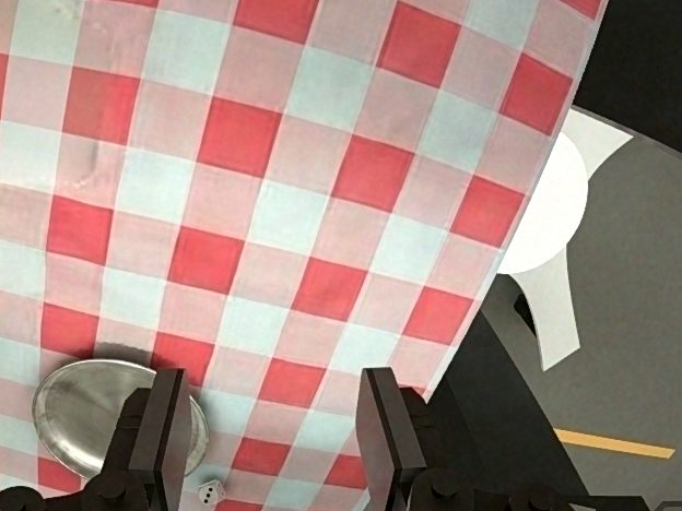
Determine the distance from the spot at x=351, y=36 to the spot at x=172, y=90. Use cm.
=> Roughly 10.3 cm.
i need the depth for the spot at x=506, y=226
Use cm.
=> About 34.6 cm from the camera.
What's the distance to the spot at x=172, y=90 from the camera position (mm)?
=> Looks like 279 mm.
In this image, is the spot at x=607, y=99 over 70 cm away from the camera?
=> no
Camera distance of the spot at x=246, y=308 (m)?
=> The depth is 0.345 m.
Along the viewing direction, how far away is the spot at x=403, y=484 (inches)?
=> Somewhere near 3.9 in.
